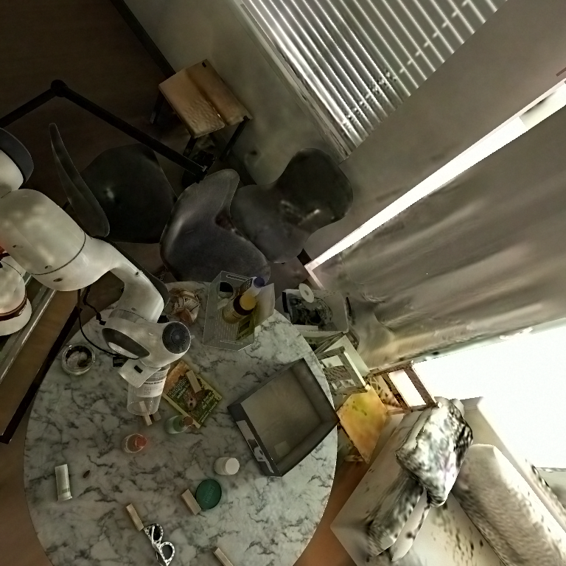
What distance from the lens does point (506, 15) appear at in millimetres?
1420

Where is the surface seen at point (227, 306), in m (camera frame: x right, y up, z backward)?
(-0.203, -0.087, -1.433)

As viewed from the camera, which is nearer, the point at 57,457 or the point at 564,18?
the point at 57,457

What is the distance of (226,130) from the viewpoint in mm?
2630

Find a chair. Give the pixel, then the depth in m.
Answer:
(120, 201), 1.771 m

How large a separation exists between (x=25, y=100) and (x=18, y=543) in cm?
217.2

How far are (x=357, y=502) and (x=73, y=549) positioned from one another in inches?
58.39

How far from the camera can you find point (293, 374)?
1546 mm

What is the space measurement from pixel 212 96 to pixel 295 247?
1.11m

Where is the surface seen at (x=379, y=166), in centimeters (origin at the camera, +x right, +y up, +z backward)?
(50.0, 60.3, -202.7)

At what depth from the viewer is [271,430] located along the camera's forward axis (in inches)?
55.71

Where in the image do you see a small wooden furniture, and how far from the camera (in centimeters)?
[197, 94], 242.8 centimeters

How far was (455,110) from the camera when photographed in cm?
167.6

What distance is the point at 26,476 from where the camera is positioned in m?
1.03

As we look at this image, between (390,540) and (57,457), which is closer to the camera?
(57,457)

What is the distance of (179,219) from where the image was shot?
165.7 centimetres

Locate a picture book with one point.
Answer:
[197, 402]

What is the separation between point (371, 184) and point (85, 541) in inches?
74.87

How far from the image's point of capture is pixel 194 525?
1188 mm

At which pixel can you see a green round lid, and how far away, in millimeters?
(209, 494), 1235 millimeters

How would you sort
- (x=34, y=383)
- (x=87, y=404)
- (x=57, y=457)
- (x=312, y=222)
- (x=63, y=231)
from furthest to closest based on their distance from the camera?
(x=312, y=222), (x=34, y=383), (x=87, y=404), (x=57, y=457), (x=63, y=231)
